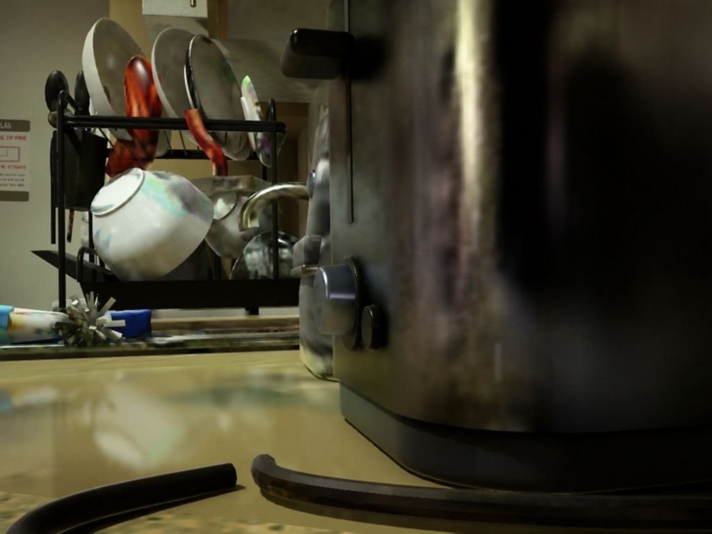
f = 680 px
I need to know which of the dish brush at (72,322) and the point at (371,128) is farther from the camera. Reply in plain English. Comparing the dish brush at (72,322) with the point at (371,128), the object at greater depth is the dish brush at (72,322).
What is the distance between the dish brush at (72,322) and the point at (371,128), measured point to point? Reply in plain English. As the crow flies, the dish brush at (72,322) to the point at (371,128) is 15.2 in.
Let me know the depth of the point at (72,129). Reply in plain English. The distance between the camera and the point at (72,129) comes out to 45.5 in.
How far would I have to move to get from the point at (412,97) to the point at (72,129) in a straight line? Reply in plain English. The real-world distance between the point at (412,97) and the point at (72,129) is approximately 44.2 in.
